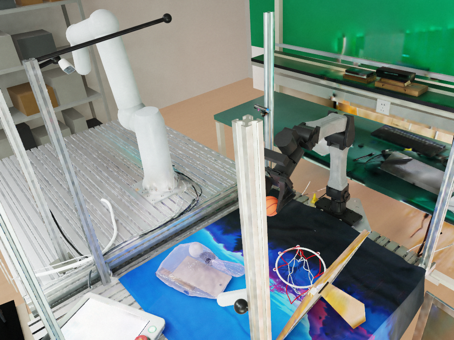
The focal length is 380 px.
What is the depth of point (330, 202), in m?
1.59
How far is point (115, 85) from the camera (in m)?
1.59
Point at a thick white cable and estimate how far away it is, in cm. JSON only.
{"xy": [115, 227], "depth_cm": 153.3}
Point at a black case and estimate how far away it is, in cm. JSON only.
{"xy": [364, 73], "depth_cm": 209.0}
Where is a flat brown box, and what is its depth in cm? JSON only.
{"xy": [372, 78], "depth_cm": 209.7}
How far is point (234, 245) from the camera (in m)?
1.52
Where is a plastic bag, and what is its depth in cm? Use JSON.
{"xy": [180, 267], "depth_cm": 137.7}
